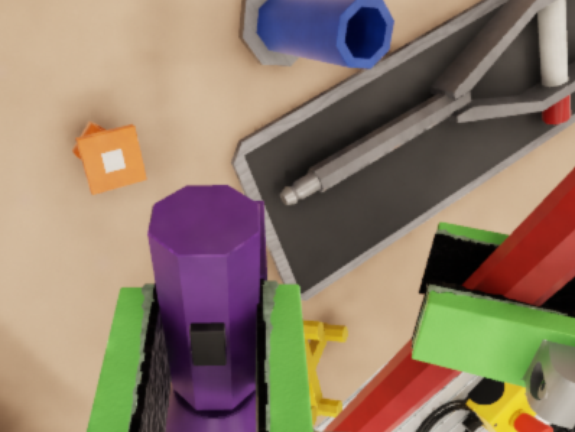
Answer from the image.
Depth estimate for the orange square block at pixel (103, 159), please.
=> 270 mm
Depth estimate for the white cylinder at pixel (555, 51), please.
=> 417 mm
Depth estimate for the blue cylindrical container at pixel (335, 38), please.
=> 254 mm
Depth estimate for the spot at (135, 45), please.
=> 293 mm
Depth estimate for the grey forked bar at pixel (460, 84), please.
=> 377 mm
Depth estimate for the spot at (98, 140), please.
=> 266 mm
